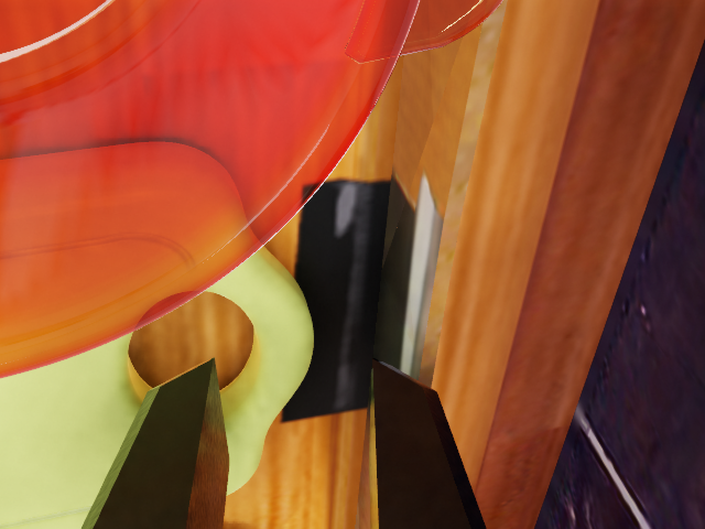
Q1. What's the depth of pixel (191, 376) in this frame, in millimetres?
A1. 118

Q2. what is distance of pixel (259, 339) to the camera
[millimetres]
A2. 139

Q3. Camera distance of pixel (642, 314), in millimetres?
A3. 161

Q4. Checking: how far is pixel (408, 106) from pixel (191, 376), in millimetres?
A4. 49

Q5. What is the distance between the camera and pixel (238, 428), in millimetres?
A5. 150

